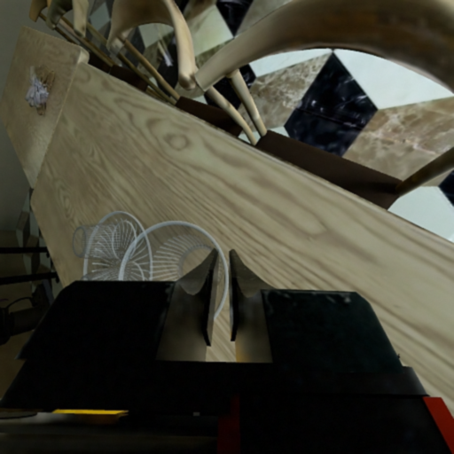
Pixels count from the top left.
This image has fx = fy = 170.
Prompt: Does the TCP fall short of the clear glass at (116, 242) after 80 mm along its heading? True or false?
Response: true

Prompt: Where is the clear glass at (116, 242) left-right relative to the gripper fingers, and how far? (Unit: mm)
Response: left by 206 mm

